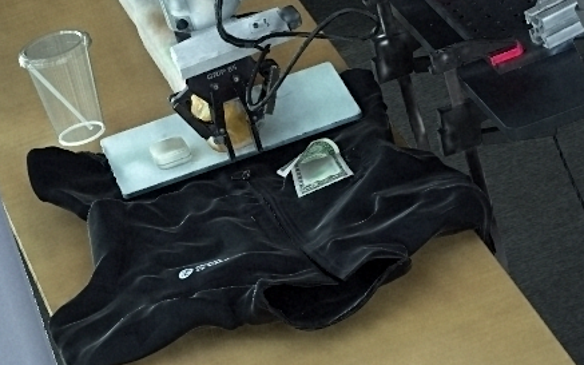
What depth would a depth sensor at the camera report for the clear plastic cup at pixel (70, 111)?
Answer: Roughly 4.53 metres
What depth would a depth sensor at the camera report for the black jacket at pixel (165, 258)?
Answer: Roughly 4.11 metres
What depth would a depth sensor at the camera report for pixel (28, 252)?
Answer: Roughly 4.31 metres
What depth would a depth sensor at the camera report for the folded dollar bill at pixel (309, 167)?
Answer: Roughly 4.24 metres
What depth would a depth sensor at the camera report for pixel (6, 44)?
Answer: Roughly 4.93 metres
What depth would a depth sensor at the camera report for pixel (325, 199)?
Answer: Roughly 4.16 metres
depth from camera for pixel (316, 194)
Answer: Roughly 4.17 metres
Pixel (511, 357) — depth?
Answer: Roughly 3.76 metres
